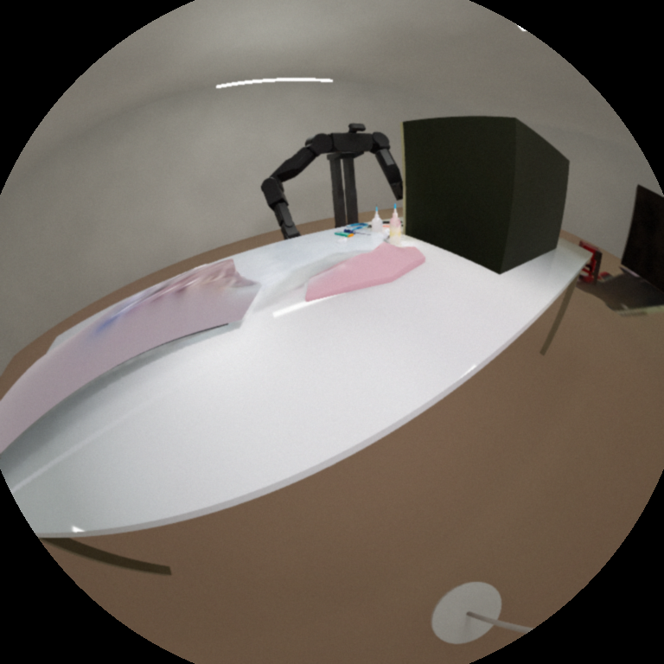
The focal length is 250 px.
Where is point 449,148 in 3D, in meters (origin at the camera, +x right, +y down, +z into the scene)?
(0.326, -0.511, 0.501)

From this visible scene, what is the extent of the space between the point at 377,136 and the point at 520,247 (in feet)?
3.746

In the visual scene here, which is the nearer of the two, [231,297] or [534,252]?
[231,297]

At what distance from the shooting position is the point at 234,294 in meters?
0.485

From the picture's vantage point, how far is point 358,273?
547 mm

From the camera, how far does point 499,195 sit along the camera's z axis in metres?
0.449

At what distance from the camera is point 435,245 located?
726 mm

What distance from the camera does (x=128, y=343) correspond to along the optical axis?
13.77 inches

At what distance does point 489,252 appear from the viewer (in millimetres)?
551

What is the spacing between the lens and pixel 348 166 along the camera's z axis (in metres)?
1.305

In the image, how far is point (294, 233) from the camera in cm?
112.2

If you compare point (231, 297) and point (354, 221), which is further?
point (354, 221)

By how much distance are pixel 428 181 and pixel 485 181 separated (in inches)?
8.14

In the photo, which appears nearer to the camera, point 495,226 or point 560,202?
point 495,226

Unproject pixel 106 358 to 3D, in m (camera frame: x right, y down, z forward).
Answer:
(-0.415, 0.049, 0.321)

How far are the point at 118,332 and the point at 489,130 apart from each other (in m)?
0.953

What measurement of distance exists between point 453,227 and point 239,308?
0.624 m

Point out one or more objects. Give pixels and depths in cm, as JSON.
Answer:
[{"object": "pink cloth", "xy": [341, 275], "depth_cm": 55.3}, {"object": "large dark box", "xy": [491, 218], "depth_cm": 50.0}]
